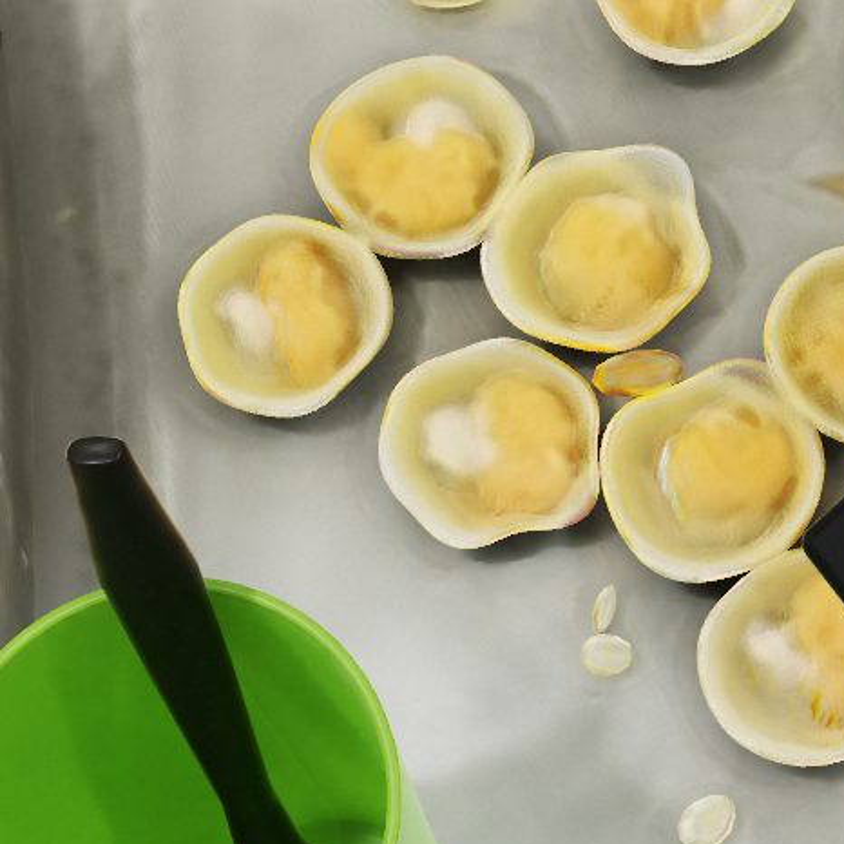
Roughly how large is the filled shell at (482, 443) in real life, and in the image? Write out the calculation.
Physical size: about 5.4 cm
Opposite edges: (380, 468), (599, 415)
Size in pixels = sqrt((599 - 380)^2 + (468 - 415)^2) = 225 px
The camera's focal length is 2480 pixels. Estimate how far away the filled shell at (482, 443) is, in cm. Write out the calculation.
Distance = focal length * physical size / size in pixels = 2480 * 5.4 / 225 = 59.5 cm
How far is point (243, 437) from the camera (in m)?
0.621
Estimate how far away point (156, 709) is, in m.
0.486
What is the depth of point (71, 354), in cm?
62.9
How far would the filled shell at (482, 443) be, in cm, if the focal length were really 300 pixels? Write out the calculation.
Distance = focal length * physical size / size in pixels = 300 * 5.4 / 225 = 7.2 cm
